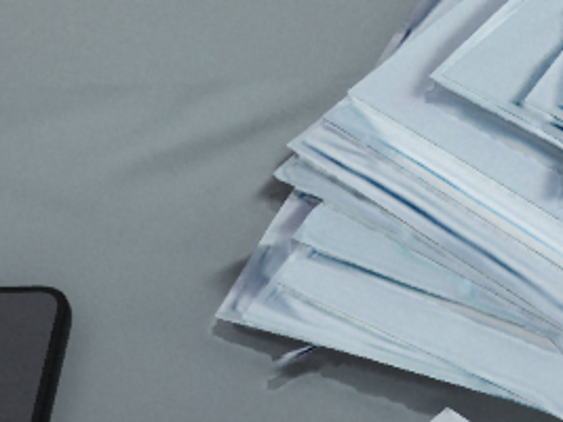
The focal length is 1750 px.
The surface at [507, 43] appears at a camera distance of 51.6 cm.
A straight line from the surface at [498, 155] to the surface at [542, 224] would be 2.8 cm long.
As the crow flies, the surface at [464, 39] to the surface at [313, 207] is 7.2 cm.
As far as I can tell, the surface at [313, 207] is 51.6 cm from the camera.
The distance from the camera to the surface at [464, 39] is 53.4 cm.
